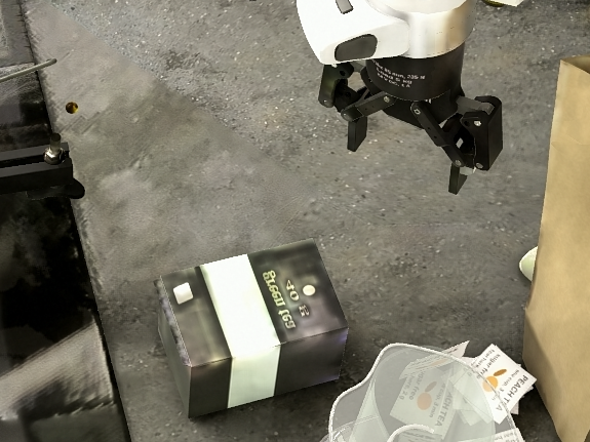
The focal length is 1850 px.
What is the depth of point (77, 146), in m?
1.628
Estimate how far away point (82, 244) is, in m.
1.572
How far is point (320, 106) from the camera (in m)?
1.679
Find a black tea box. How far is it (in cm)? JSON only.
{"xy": [257, 322], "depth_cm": 144.6}
